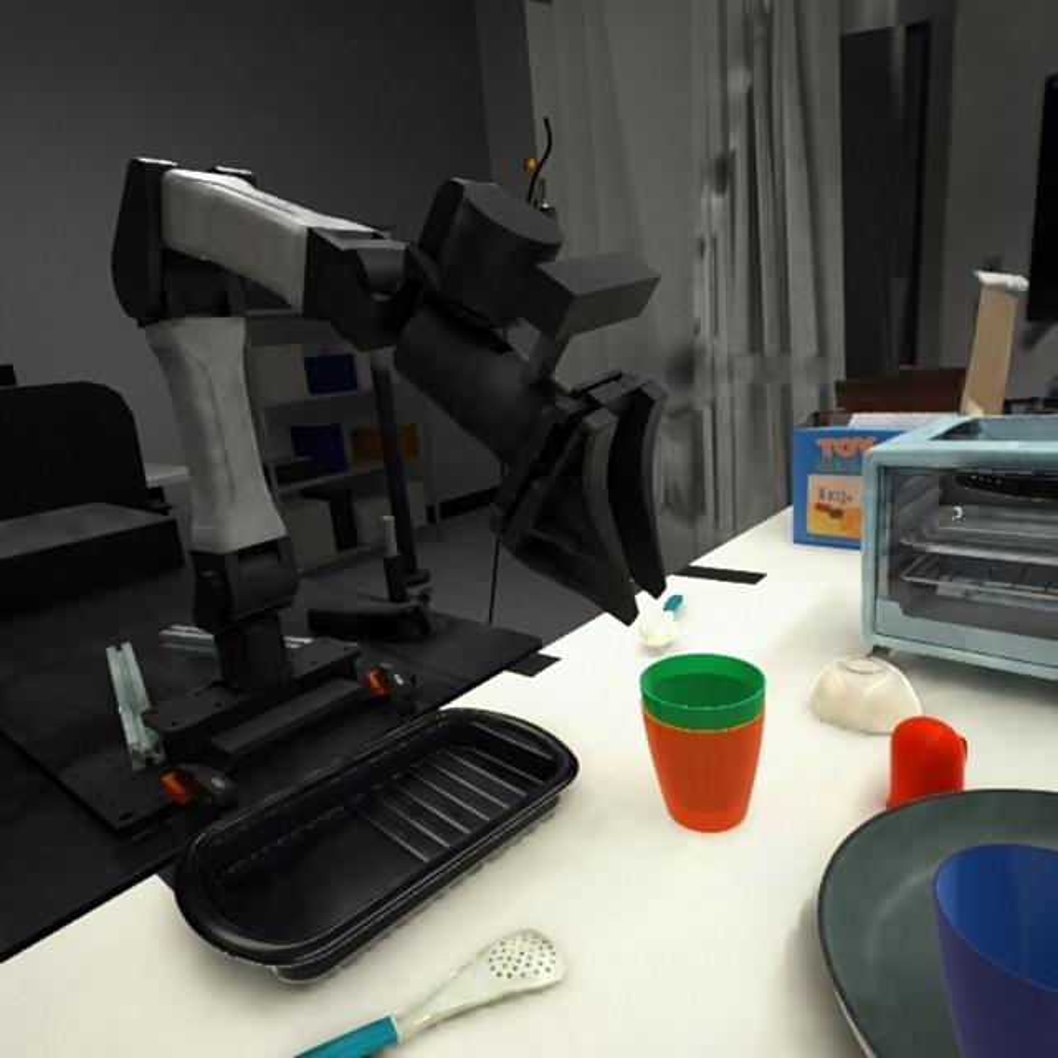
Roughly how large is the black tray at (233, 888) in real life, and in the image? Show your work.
Actual span ≈ 25.2 cm
Edge pixels: (208, 942), (517, 717)
Apparent span = √((517 - 208)² + (942 - 717)²) = 382 px
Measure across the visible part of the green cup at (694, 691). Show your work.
Actual span ≈ 7.4 cm
Edge pixels: (640, 691), (765, 691)
Apparent span = 765 - 640 = 125 px
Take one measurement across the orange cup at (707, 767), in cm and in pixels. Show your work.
Actual span ≈ 6.2 cm
Edge pixels: (653, 764), (756, 770)
Apparent span = √((756 - 653)² + (770 - 764)²) = 103 px
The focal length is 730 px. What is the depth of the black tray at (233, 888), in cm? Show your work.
Depth = focal length · actual span / apparent span = 730 · 25.2 / 382 = 48.2 cm
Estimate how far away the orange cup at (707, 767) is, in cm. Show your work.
Depth = focal length · actual span / apparent span = 730 · 6.2 / 103 = 43.9 cm
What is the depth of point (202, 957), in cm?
40.0
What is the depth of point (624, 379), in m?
0.415
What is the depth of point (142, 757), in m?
0.632
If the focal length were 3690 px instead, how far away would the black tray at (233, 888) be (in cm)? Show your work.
Depth = focal length · actual span / apparent span = 3690 · 25.2 / 382 = 243.4 cm
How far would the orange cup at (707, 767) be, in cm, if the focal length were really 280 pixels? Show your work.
Depth = focal length · actual span / apparent span = 280 · 6.2 / 103 = 16.9 cm
